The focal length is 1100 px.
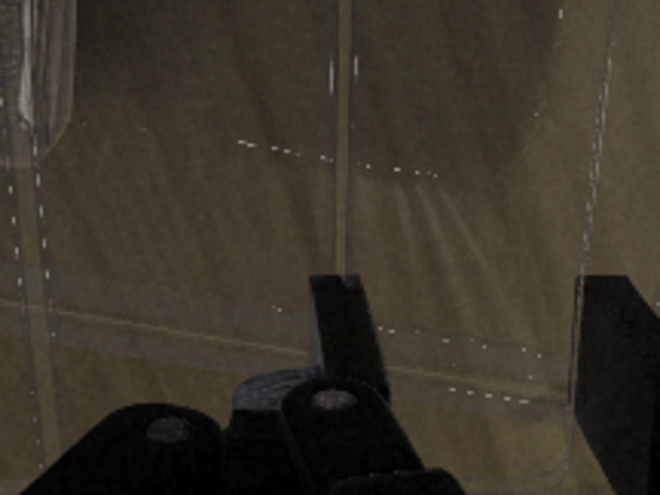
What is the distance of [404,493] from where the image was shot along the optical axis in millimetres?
96

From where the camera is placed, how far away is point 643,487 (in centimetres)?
13.8

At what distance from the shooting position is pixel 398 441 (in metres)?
0.113

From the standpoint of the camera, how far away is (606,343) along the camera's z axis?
0.151 meters

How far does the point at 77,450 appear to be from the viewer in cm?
11.0
